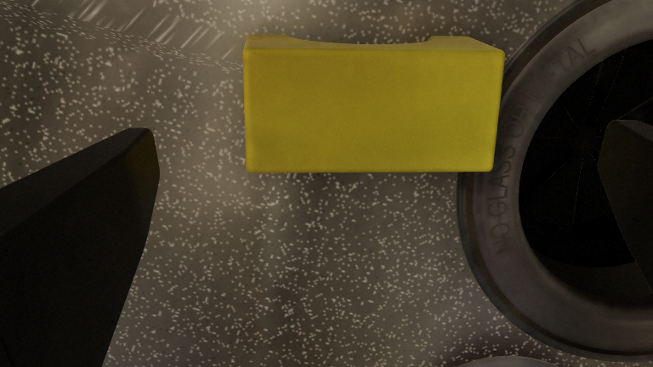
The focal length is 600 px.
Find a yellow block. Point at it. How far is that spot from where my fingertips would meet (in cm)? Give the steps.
Where the fingertips would meet: pixel (378, 151), depth ≈ 11.1 cm
Yellow block: pixel (293, 90), depth ≈ 13.6 cm
Ahead = object depth − fingertip depth = 13.6 − 11.1 = 2.5 cm
Right of the fingertips ≈ -1.7 cm
Down from the fingertips ≈ -1.5 cm
Distance = √(ahead² + right² + down²) = √(2.5² + (-1.7)² + (-1.5)²) = 3.4 cm
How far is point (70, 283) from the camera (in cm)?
8.0
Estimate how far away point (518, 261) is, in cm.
18.6
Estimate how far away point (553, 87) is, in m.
0.17
